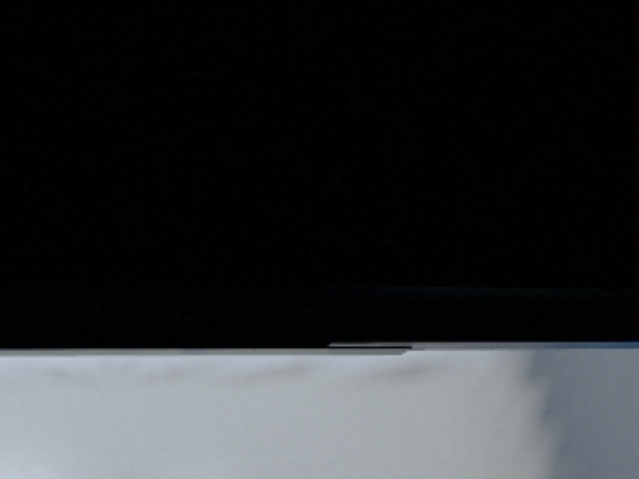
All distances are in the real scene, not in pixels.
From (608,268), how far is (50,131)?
1.094 m

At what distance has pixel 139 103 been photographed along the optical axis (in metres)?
0.638

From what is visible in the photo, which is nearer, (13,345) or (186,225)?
(186,225)

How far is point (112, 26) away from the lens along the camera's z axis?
522mm

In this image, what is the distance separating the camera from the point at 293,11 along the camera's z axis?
54.2 cm

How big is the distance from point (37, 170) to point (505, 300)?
1.008 metres

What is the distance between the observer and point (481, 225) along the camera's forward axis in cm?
107.6

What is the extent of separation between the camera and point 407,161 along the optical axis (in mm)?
836

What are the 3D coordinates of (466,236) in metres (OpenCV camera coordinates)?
(0.230, -0.009, 1.116)

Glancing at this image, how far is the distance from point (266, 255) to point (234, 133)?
1.397 ft

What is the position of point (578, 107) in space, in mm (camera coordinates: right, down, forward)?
(273, -147, 761)

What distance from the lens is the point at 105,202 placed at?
2.787 ft

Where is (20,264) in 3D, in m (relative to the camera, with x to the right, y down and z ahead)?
(-0.531, 0.046, 1.046)

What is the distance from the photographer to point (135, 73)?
589 mm

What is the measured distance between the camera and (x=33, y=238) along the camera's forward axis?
3.098ft

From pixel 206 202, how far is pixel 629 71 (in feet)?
1.675

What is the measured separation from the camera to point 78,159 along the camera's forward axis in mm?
729

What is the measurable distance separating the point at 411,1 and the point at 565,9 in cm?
13.9

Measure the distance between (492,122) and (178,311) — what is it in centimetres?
70.7
